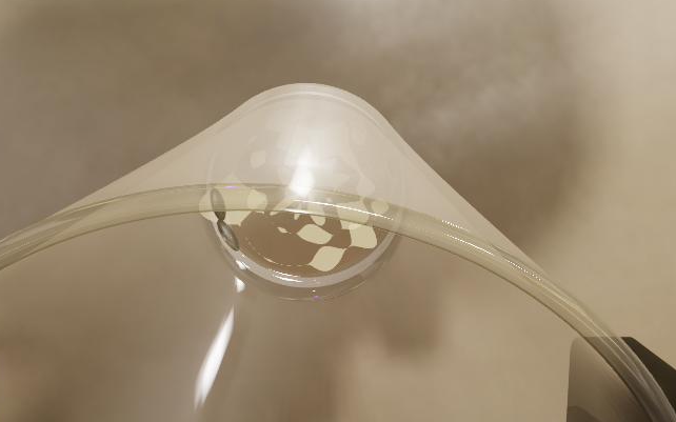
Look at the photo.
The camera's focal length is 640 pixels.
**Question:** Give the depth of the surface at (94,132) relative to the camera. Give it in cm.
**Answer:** ~26.1 centimetres

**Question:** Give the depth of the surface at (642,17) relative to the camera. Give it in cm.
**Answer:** ~25.4 centimetres

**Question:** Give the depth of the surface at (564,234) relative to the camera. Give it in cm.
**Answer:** ~27.6 centimetres

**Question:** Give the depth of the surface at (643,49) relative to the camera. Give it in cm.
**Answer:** ~25.8 centimetres

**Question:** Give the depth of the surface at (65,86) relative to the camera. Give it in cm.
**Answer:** ~25.7 centimetres

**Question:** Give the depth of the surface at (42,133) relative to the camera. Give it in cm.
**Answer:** ~26.1 centimetres

